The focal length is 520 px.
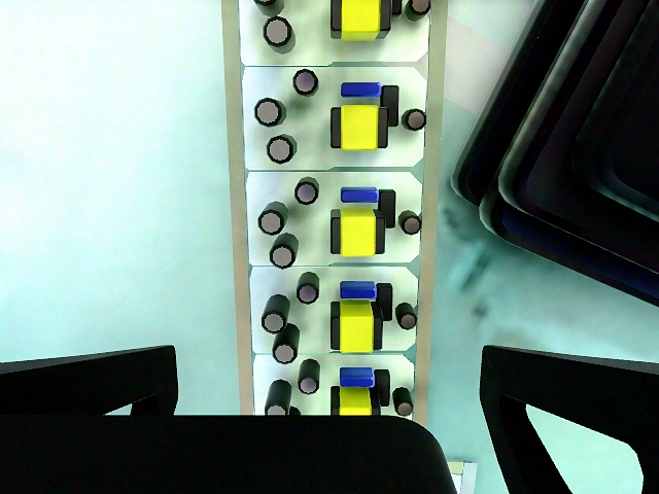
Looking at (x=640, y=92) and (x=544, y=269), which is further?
(x=544, y=269)

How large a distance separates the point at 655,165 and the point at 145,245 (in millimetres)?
139

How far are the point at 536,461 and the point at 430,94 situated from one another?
101 mm

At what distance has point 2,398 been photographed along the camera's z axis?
0.06 meters

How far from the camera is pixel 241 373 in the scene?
17.5 cm

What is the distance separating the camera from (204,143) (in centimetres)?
15.8

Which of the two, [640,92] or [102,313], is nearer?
[640,92]

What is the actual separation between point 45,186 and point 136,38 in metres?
0.05

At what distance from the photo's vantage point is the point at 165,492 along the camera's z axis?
40 mm

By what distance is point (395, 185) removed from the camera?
0.522ft

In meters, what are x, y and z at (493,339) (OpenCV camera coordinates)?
(0.055, 0.031, 0.173)

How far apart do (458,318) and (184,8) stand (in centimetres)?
12.7

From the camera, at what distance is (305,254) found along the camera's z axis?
164mm

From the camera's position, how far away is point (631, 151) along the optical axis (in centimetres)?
10.2

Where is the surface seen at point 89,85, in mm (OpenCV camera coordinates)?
(-71, -48, 154)

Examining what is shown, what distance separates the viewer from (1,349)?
0.572 ft
